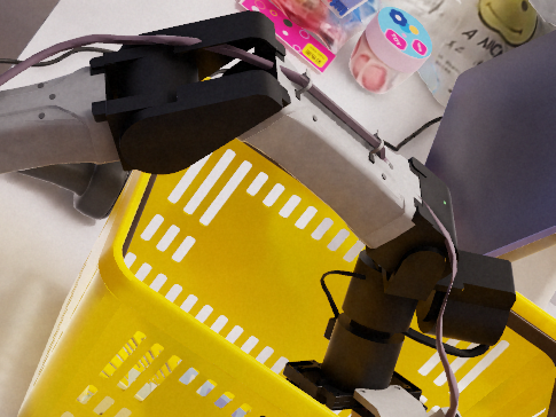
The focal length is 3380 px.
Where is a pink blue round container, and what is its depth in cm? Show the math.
Position in the image: (391, 78)
Edge pixels: (353, 49), (396, 86)
Span in pixels = √((396 - 353)² + (86 - 49)²) = 57 px
Physical span ≈ 5.5 cm
Distance from the camera = focal length · physical span / span in pixels = 3380 · 5.5 / 57 = 326.1 cm
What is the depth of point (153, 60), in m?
2.527
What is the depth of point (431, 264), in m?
2.628
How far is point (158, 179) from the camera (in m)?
2.793
